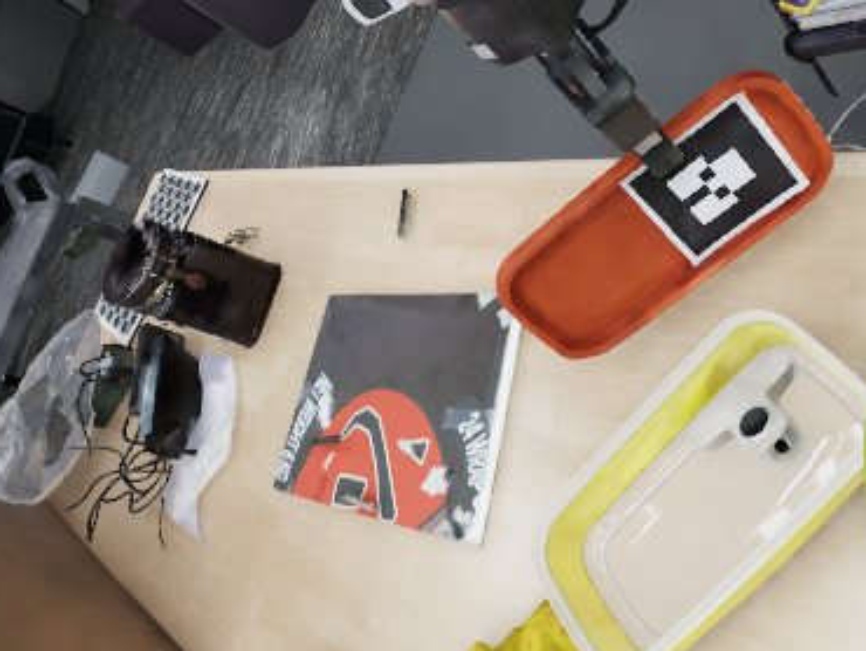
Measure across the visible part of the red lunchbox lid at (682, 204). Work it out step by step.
Physical span ≈ 23.6 cm
Endpoints: (524, 326), (807, 109)
Apparent span = sqrt((807 - 524)^2 + (326 - 109)^2) = 357 px
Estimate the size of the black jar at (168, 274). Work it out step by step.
Physical span ≈ 19.7 cm
Endpoints: (112, 255), (269, 308)
Apparent span = sqrt((269 - 112)^2 + (308 - 255)^2) = 166 px
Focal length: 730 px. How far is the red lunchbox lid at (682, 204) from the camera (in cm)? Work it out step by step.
Depth = focal length * physical span / apparent span = 730 * 23.6 / 357 = 48.3 cm
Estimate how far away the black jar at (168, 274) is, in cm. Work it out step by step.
Depth = focal length * physical span / apparent span = 730 * 19.7 / 166 = 86.6 cm
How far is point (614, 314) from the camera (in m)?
0.538
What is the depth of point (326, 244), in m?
0.926
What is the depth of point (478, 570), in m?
0.598
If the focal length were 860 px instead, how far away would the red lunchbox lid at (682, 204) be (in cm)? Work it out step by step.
Depth = focal length * physical span / apparent span = 860 * 23.6 / 357 = 56.9 cm
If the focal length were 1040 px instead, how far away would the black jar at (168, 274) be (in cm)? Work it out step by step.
Depth = focal length * physical span / apparent span = 1040 * 19.7 / 166 = 123.4 cm
